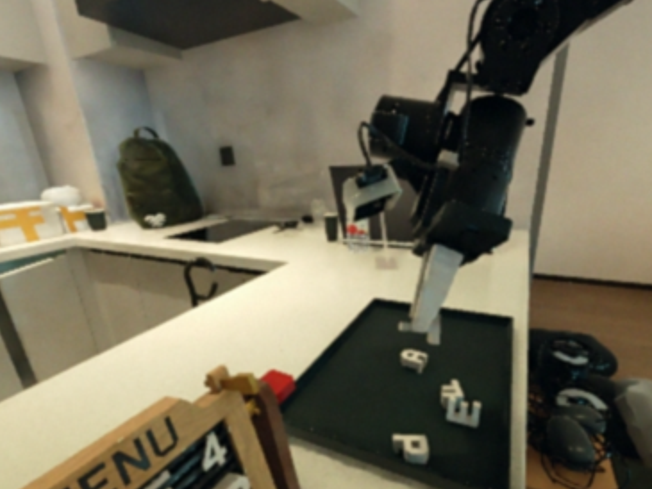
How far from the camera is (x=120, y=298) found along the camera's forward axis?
154.1 cm

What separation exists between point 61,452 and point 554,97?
1404 millimetres

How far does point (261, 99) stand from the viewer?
1622 millimetres

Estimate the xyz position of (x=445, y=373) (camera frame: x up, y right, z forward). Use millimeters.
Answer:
(-169, 155, 428)

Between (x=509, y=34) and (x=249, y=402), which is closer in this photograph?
(x=249, y=402)

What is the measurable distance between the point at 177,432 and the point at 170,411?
1.4 centimetres

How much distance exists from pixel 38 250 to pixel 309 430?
5.259 ft

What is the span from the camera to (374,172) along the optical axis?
268 millimetres

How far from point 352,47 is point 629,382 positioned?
65.38 inches

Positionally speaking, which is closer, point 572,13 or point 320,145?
point 572,13

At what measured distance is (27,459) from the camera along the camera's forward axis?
1.103ft

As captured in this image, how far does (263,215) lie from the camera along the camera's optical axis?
1772 mm

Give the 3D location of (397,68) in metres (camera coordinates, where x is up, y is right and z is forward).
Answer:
(0.617, 0.258, 1.315)

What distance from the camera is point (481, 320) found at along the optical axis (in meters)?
0.558

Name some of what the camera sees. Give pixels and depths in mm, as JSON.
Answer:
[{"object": "red block", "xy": [274, 379], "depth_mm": 267}, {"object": "cabinet door", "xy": [38, 318], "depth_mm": 1375}, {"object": "backpack", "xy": [170, 202], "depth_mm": 1636}]

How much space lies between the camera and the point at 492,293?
0.686 metres

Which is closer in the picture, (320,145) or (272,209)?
(320,145)

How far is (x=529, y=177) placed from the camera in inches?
46.40
